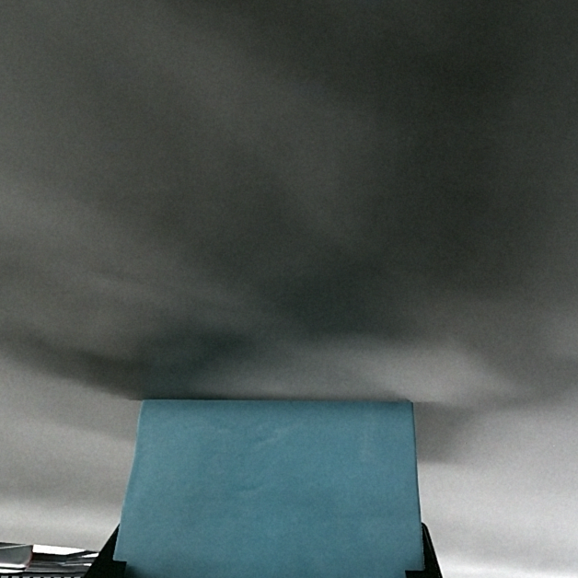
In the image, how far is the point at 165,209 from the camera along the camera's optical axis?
0.076 m

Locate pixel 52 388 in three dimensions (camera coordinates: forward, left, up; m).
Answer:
(0.139, 0.050, -0.021)

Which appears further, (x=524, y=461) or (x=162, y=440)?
(x=524, y=461)

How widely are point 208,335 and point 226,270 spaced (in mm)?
24

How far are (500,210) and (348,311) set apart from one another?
0.033 metres

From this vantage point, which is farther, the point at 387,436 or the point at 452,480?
the point at 452,480

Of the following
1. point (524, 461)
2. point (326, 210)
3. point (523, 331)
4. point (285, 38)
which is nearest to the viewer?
point (285, 38)

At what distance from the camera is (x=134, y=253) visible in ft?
0.280

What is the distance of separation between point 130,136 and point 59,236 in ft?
0.078

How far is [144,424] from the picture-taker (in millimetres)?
141

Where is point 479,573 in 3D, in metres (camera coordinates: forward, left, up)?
(0.598, -0.176, -0.264)

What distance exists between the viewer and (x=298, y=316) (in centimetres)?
10.1

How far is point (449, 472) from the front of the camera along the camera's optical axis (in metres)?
0.203

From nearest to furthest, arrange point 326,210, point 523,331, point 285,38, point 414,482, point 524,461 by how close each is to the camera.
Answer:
point 285,38 < point 326,210 < point 523,331 < point 414,482 < point 524,461

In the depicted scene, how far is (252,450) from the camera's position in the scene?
0.448 ft

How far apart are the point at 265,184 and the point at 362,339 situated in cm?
4.6

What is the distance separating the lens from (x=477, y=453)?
179 mm

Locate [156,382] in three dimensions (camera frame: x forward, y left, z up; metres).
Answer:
(0.133, 0.027, -0.019)

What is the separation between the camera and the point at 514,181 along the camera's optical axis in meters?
0.068

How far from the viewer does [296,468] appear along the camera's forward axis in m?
0.134

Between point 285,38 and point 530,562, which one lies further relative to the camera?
point 530,562

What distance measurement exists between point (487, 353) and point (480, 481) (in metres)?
0.119

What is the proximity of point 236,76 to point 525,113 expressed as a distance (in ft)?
0.088
